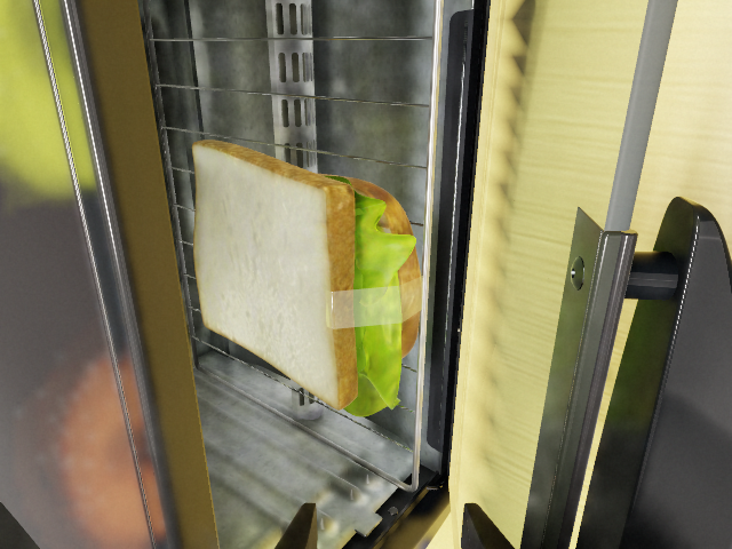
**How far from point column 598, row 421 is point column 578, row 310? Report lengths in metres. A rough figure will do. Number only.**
0.22

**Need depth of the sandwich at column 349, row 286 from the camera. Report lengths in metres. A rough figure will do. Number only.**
0.23

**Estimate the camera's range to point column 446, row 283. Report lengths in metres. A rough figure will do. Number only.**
0.27

